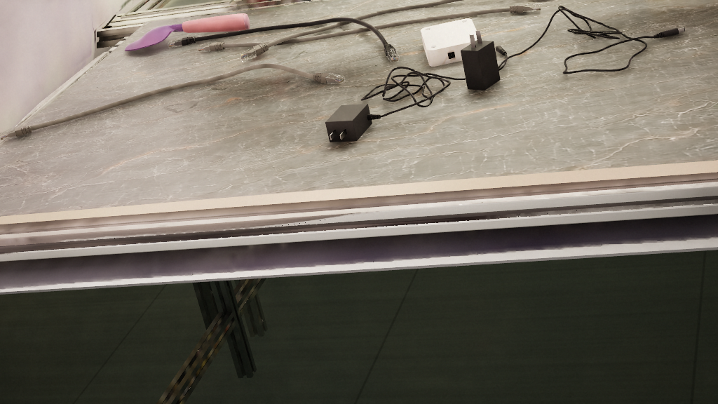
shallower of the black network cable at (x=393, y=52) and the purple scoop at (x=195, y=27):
The black network cable.
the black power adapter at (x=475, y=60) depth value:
5.1 ft.
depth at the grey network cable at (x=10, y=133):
5.8 ft.
